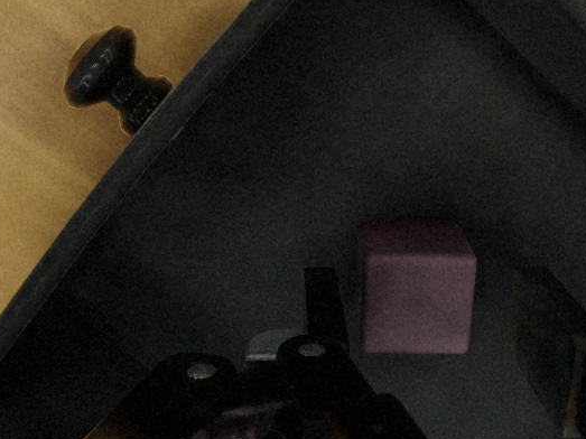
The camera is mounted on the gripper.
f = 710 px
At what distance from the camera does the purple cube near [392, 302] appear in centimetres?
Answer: ~16.2 centimetres
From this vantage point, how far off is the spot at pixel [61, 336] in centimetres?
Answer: ~17.9 centimetres
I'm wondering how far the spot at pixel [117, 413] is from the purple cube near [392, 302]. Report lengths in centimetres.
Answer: ~7.7 centimetres
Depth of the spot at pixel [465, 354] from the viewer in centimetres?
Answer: ~19.4 centimetres
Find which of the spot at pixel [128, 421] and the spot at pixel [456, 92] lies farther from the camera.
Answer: The spot at pixel [456, 92]
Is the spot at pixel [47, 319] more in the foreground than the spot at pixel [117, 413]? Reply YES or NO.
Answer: NO
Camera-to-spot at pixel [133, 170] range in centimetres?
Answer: ~11.8 centimetres
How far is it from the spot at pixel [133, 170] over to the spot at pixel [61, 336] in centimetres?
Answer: ~7.8 centimetres
